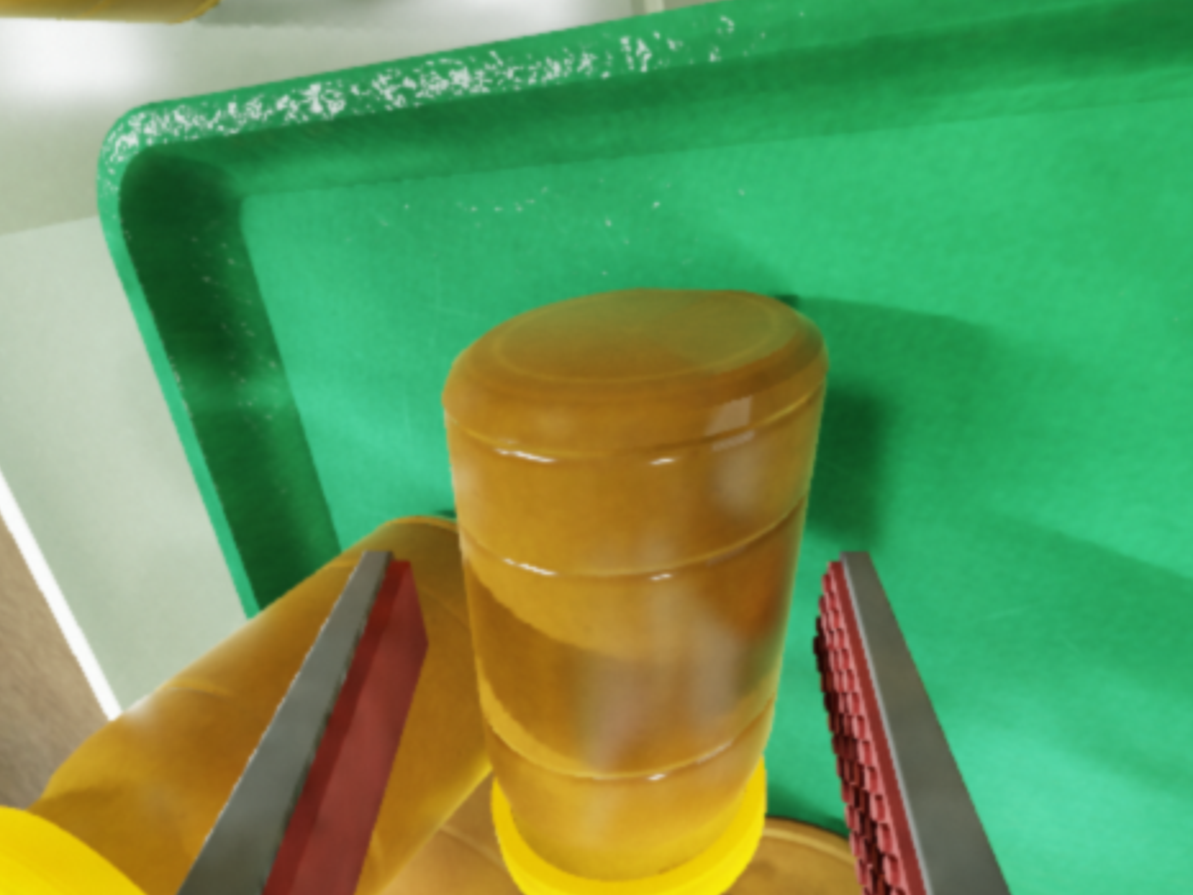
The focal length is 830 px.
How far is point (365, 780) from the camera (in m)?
0.118
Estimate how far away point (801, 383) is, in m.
0.124
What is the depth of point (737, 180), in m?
0.149
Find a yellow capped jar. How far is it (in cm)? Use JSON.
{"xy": [670, 442], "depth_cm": 11.3}
